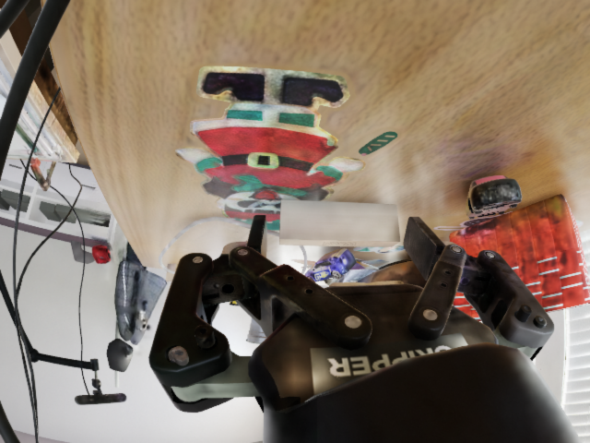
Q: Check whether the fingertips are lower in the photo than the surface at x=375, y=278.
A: No.
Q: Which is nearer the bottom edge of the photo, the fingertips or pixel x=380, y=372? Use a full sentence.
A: Pixel x=380, y=372 is closer to the bottom edge than the fingertips.
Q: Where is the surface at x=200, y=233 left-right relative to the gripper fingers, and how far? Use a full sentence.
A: The side-to-side move that centers the gripper on the surface at x=200, y=233 is 113 mm to the left.
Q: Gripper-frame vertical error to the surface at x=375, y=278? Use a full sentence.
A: In the tool frame, the vertical correction needed to align with the surface at x=375, y=278 is 129 mm down.
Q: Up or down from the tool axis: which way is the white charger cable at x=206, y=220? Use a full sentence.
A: For pointing at the white charger cable at x=206, y=220, the required vertical shift in the gripper's frame is down.
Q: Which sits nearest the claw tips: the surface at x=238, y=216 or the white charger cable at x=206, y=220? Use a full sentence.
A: Comparing distances from the fingertips to the surface at x=238, y=216 and to the white charger cable at x=206, y=220, the shorter one belongs to the surface at x=238, y=216.
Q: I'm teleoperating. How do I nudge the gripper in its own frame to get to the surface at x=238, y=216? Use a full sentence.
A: Using the gripper's own axes, the move from the fingertips to the surface at x=238, y=216 is 67 mm to the left, 10 mm down and 32 mm forward.
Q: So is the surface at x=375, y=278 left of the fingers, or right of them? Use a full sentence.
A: To bring the tool in line with the surface at x=375, y=278, nudge it right.
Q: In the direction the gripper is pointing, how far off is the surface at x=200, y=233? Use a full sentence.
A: The gripper's remaining advance to be level with the surface at x=200, y=233 is 69 mm.
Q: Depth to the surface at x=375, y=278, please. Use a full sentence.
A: The camera's distance to the surface at x=375, y=278 comes out to 325 mm.
